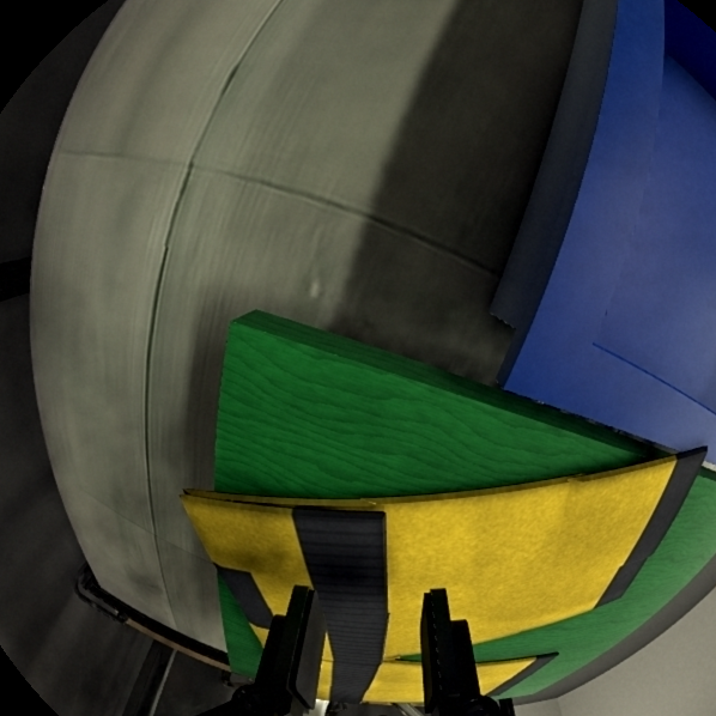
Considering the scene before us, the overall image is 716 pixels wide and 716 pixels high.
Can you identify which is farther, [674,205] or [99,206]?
[99,206]

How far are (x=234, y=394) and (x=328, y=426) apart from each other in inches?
1.26

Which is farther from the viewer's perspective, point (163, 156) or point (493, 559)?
point (163, 156)

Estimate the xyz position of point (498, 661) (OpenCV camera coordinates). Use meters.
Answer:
(0.100, 0.229, 0.153)

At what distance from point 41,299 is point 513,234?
0.340m

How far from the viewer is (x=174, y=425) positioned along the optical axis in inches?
7.69

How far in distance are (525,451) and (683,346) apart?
6.65 inches

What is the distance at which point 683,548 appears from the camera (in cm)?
11.0

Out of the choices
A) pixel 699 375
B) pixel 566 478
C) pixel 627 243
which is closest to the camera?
pixel 627 243

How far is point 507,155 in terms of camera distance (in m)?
0.129

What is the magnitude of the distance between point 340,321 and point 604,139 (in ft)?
0.449

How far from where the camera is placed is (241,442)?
0.104 m

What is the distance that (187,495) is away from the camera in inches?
4.24

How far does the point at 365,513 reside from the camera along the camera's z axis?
0.327ft

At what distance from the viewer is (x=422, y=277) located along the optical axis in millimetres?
153

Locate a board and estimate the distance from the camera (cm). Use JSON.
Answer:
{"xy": [390, 407], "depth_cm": 9.5}

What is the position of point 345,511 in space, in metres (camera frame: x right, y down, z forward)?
(-0.005, 0.051, 0.101)

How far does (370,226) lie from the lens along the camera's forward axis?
0.485 feet
